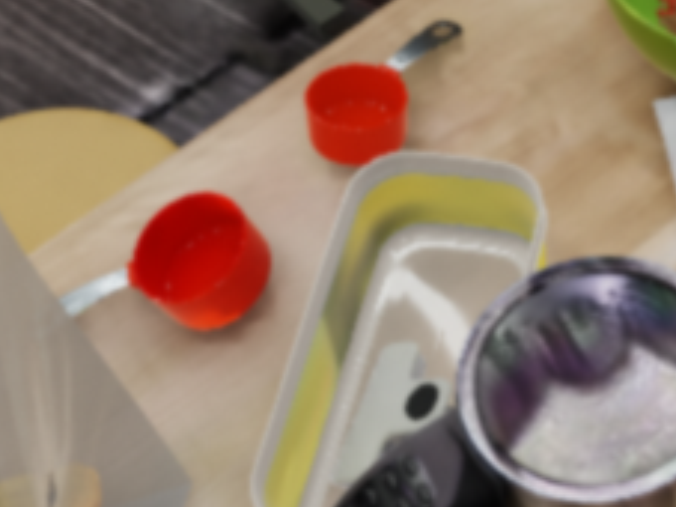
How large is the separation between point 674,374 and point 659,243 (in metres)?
0.309

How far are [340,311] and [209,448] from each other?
10.5 cm

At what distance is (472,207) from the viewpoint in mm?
1005

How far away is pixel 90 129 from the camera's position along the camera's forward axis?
1552 mm

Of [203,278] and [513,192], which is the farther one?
[203,278]

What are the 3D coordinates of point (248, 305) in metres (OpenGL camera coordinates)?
(-0.051, -0.030, -1.017)

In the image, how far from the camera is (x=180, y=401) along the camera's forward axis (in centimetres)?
100.9

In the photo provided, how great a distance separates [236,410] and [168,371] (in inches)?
2.02

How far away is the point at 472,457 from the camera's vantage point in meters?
0.715

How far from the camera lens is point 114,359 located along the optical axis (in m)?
1.035

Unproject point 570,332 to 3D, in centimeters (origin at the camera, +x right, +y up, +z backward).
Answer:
(9.5, -3.2, -71.8)

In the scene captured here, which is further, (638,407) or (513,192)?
(513,192)

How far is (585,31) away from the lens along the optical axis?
109.9cm

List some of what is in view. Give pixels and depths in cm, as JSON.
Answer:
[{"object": "red measuring cup", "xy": [340, 117], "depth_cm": 108.9}, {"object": "steel kettle", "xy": [650, 445], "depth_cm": 68.7}]

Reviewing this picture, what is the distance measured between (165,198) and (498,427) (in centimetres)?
43.5

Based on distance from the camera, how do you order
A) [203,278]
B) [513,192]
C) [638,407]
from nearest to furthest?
1. [638,407]
2. [513,192]
3. [203,278]

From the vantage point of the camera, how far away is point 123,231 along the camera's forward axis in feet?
3.564

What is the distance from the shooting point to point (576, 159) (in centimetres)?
104.5
